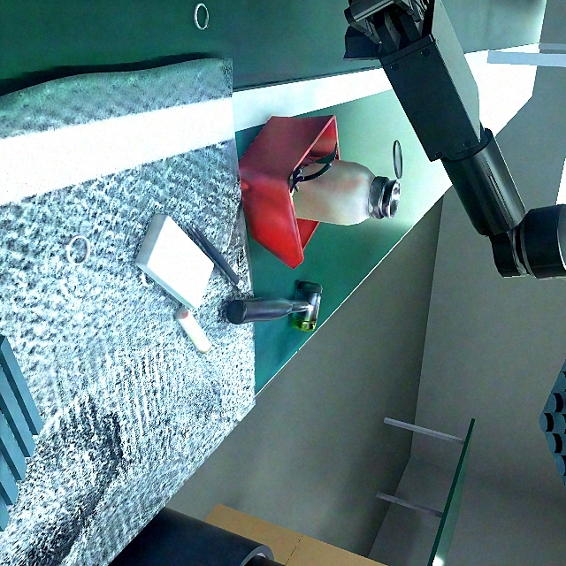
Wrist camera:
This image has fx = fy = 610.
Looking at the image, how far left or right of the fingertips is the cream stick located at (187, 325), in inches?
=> left 3.2
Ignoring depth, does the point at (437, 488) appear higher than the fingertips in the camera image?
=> no
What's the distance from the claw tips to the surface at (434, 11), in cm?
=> 40.9
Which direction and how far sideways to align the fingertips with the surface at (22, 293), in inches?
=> left 6.1
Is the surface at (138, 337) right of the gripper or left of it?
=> left
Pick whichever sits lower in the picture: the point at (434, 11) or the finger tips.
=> the finger tips
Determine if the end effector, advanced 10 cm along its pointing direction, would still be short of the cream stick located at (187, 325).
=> yes
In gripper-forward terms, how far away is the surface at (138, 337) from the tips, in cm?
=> 25.3
